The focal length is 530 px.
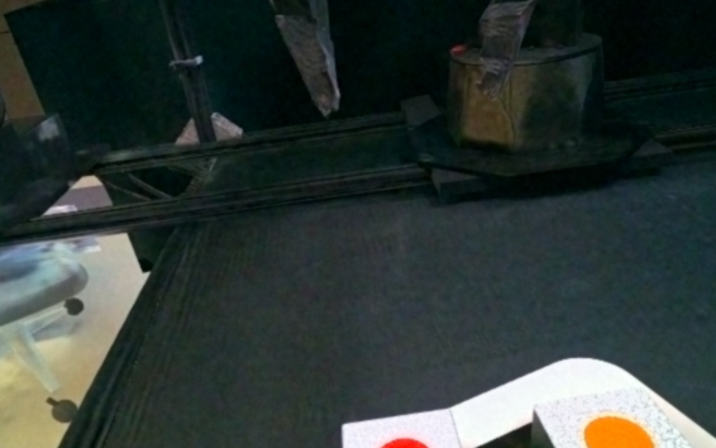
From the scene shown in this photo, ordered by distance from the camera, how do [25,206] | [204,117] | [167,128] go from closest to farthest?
[25,206]
[204,117]
[167,128]

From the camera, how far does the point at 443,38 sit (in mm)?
633

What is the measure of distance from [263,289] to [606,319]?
0.209 metres

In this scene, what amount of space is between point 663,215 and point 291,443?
0.300 m

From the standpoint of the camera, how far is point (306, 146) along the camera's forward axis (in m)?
0.611

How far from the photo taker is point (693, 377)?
0.782 ft

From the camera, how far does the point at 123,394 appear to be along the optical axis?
27.7 cm

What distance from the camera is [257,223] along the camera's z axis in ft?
1.449

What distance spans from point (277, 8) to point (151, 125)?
506 mm

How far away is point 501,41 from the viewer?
0.167m

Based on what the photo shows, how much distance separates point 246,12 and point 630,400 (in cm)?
52.6

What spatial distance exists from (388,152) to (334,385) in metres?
0.338

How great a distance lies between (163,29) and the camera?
22.82 inches

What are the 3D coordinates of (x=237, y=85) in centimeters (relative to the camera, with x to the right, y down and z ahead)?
(-13.5, -15.4, 59.6)

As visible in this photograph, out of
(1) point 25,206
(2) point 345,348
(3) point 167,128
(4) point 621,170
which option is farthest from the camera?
(3) point 167,128

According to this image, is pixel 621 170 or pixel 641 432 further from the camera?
pixel 621 170

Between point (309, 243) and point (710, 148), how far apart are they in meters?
0.359

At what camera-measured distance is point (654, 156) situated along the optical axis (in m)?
0.415

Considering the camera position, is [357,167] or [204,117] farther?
[204,117]

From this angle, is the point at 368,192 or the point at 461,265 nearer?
the point at 461,265

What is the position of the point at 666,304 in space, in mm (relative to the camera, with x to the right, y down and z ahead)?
(169, 44, 286)

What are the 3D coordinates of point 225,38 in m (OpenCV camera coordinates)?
(-0.141, -0.197, 0.574)

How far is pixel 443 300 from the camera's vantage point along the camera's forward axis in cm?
31.4
